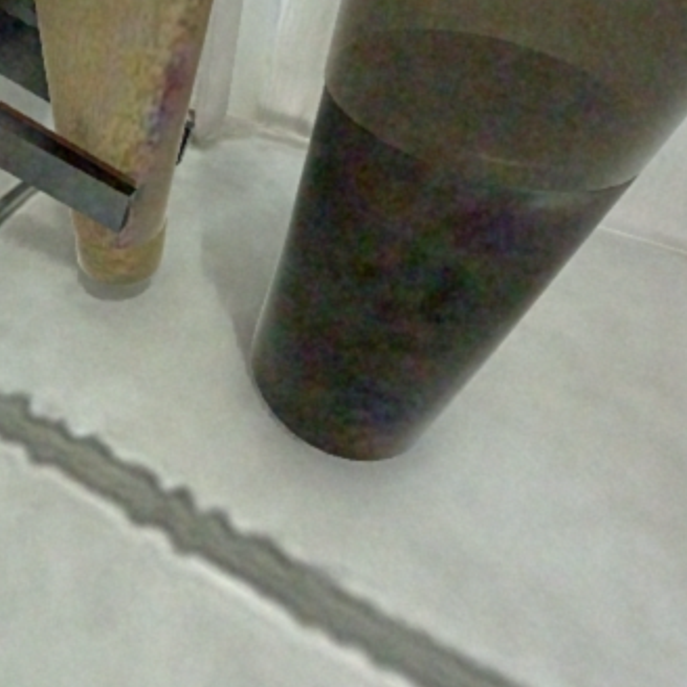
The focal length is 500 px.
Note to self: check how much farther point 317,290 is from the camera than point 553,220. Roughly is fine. 3 centimeters
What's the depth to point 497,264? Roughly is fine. 10 centimeters
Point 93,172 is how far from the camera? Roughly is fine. 11 centimeters
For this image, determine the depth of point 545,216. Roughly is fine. 9 centimeters
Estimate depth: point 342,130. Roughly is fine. 9 centimeters
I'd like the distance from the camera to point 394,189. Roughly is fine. 9 centimeters
